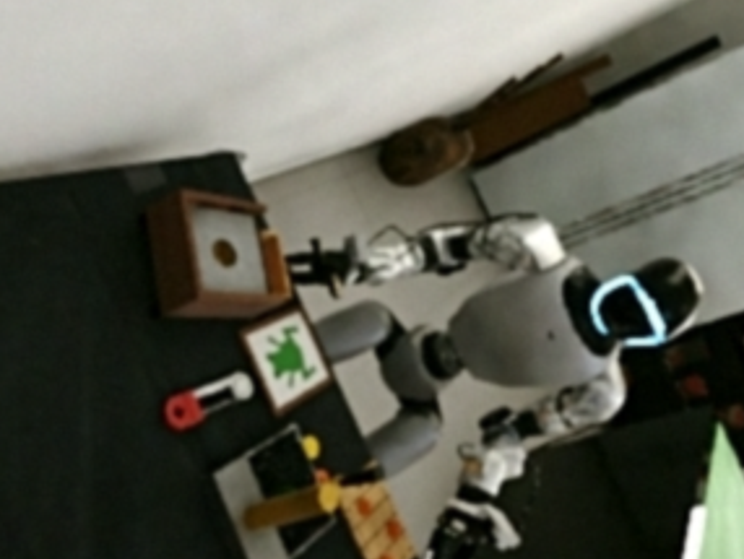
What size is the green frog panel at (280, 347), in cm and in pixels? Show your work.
Physical span: about 12.9 cm
Edges: (267, 318), (303, 399)
Apparent span = sqrt((303 - 267)^2 + (399 - 318)^2) = 89 px
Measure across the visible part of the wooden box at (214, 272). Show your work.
Physical span: about 15.7 cm
Edges: (214, 195), (214, 317)
Apparent span = 317 - 195 = 122 px
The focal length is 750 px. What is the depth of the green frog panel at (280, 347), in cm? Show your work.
Distance = focal length * physical span / apparent span = 750 * 12.9 / 89 = 108.7 cm
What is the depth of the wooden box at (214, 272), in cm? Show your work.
Distance = focal length * physical span / apparent span = 750 * 15.7 / 122 = 96.5 cm
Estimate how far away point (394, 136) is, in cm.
289.8
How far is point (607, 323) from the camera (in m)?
1.149
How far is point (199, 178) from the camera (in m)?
1.078
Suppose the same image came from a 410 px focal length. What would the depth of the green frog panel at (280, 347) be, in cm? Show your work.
Distance = focal length * physical span / apparent span = 410 * 12.9 / 89 = 59.4 cm
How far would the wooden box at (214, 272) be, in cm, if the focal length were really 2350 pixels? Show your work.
Distance = focal length * physical span / apparent span = 2350 * 15.7 / 122 = 302.4 cm
